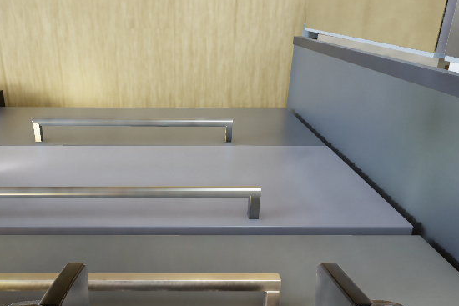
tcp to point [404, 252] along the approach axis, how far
236 millimetres
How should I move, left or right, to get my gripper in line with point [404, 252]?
right
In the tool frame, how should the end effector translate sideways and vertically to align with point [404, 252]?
206 millimetres right / 75 millimetres down
